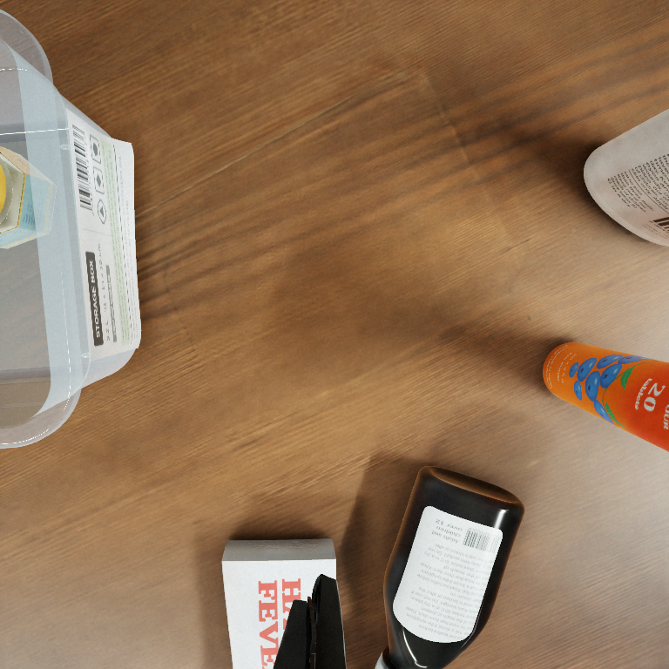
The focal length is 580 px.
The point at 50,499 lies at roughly 11.1 inches from the camera.
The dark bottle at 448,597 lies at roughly 9.7 inches from the camera.
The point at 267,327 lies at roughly 10.8 inches from the camera.
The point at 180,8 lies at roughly 10.3 inches from the camera.
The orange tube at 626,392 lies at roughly 7.6 inches from the camera.
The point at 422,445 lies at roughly 10.9 inches from the camera.
